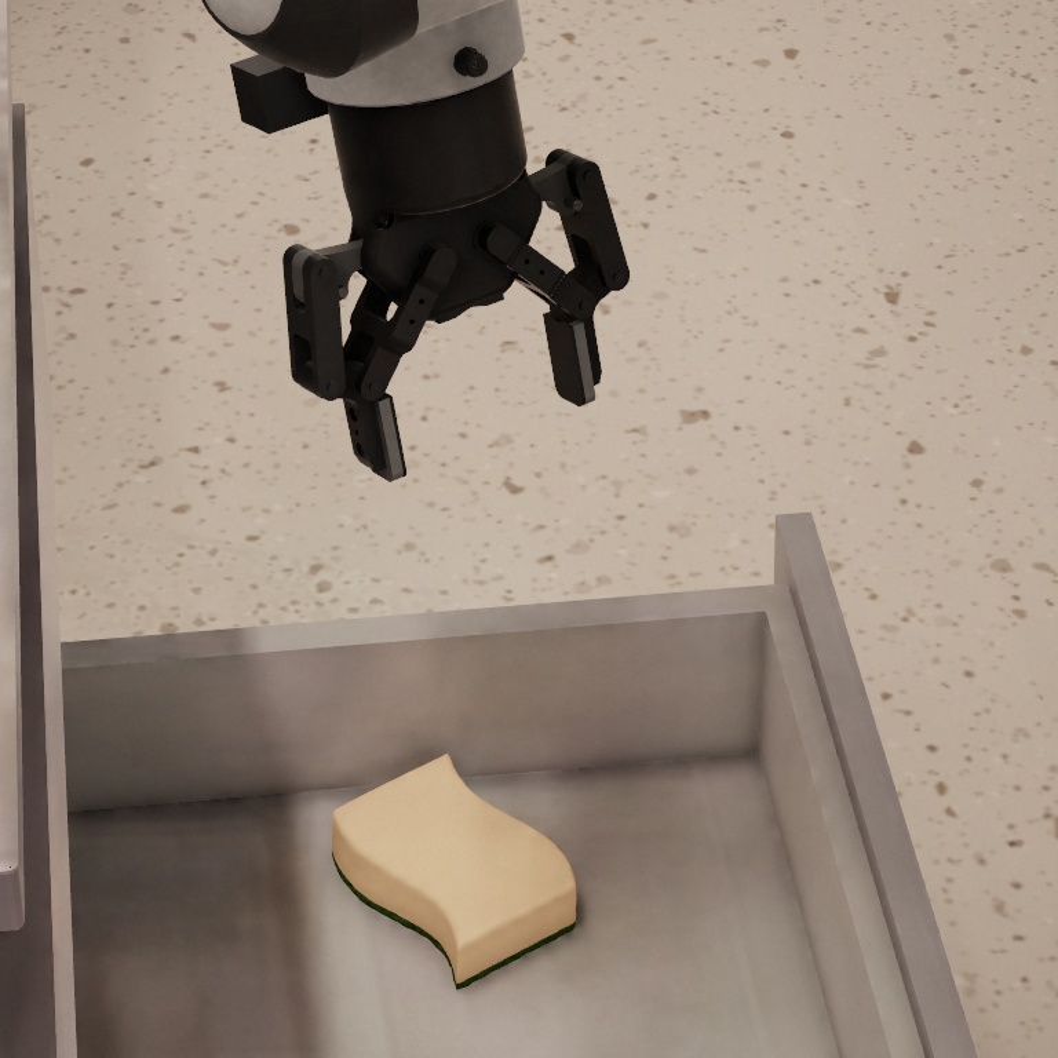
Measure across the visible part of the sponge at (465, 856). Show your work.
Physical size ≈ 7.1 cm
Opposite edges: (402, 925), (506, 813)
Apparent size = √((506 − 402)² + (925 − 813)²) = 153 px
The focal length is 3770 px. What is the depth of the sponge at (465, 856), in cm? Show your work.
Depth = focal length × physical size / apparent size = 3770 × 7.1 / 153 = 174.9 cm
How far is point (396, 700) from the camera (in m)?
1.758
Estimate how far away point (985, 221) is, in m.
2.893
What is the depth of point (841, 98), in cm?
303.5
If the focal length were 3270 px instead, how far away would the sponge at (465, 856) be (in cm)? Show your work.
Depth = focal length × physical size / apparent size = 3270 × 7.1 / 153 = 151.7 cm
